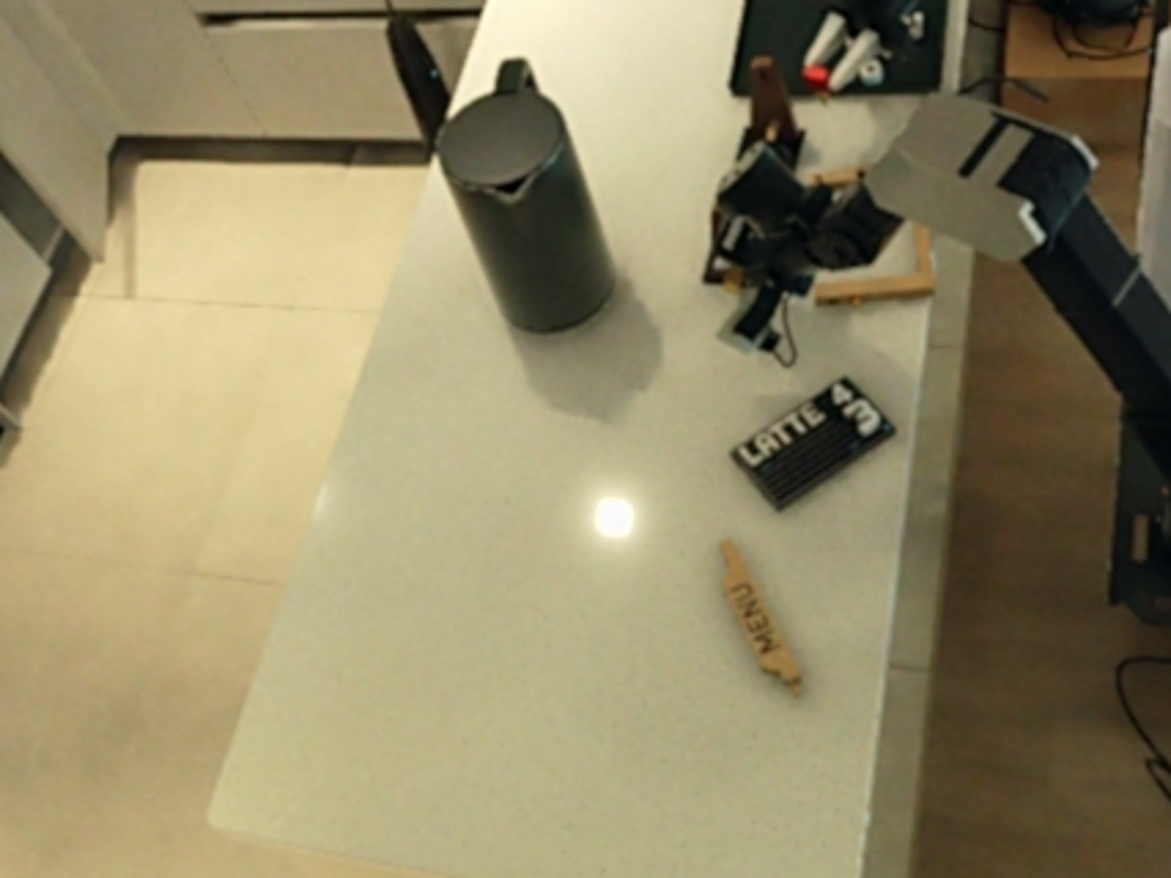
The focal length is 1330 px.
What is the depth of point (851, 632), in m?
1.184
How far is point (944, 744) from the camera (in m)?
1.921
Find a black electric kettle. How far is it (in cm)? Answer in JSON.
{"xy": [527, 141], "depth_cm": 124.2}
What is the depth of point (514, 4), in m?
1.700
